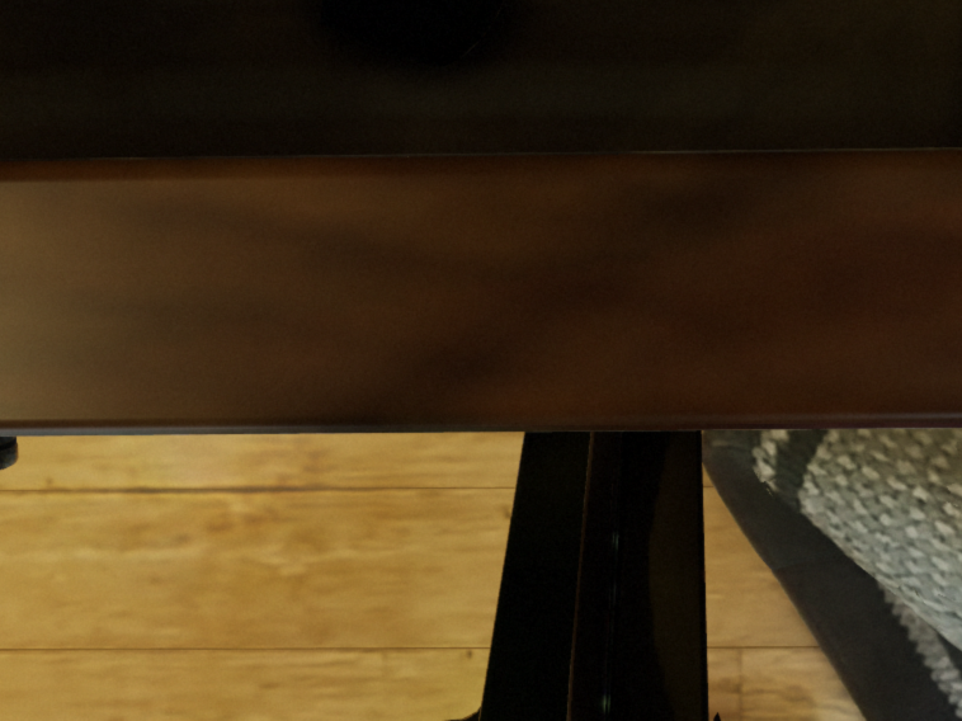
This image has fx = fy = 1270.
Give the straight-line distance between the spot at column 949, row 29 and the tool tip. Use centimeters. Leave out the unit.
17.2

how far forward along the gripper's pointing direction is the spot at column 749, row 105 relative to the finger tips
Use centimeters. Leave out the unit.
14.9

Does the spot at column 749, row 105 appear on the left or right relative to the tool tip?
right

Along the gripper's pointing direction, would the spot at column 92, row 97 lie beyond a 20 cm advance?
no

Lateral offset, tool tip to the spot at column 92, row 97 in centimeters? Leave out the unit. Positive means right.
-10.6

